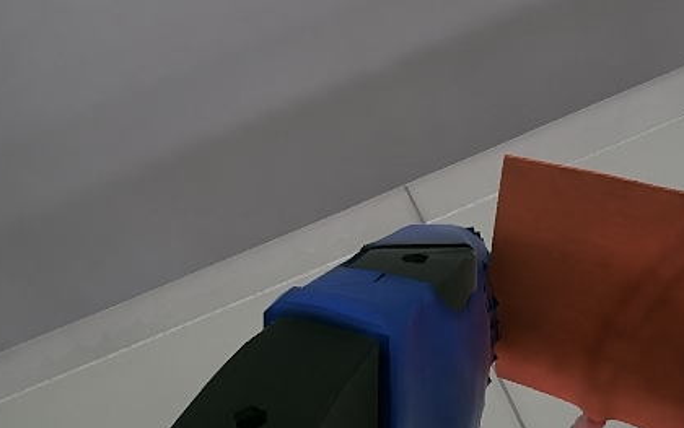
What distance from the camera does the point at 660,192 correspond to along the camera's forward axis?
0.096 m

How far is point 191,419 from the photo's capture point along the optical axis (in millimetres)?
82

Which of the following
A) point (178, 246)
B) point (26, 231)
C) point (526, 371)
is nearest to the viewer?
point (526, 371)

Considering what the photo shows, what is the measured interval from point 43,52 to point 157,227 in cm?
13.0

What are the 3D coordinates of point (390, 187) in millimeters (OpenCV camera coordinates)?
(25, -14, 691)

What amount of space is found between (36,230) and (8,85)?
0.306 ft

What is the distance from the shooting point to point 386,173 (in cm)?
68.1

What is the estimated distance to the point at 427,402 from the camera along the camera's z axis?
9.7cm

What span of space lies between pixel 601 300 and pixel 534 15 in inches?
21.15

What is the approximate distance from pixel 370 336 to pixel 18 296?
1.943ft

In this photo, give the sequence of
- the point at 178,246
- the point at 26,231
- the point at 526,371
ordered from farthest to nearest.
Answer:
1. the point at 178,246
2. the point at 26,231
3. the point at 526,371

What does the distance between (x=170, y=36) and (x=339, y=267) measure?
481 mm

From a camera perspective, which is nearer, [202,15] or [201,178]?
[202,15]

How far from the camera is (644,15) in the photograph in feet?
2.154

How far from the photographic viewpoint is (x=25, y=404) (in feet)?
1.369

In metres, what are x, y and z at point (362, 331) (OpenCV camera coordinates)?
(0.001, 0.008, 0.089)

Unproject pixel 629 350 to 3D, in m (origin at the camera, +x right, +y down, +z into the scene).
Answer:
(0.025, 0.012, 0.111)

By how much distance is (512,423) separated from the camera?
377mm

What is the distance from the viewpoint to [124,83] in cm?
57.6

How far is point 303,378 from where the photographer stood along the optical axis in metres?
0.085

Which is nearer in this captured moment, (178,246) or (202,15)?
(202,15)

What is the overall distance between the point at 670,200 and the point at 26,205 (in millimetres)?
543
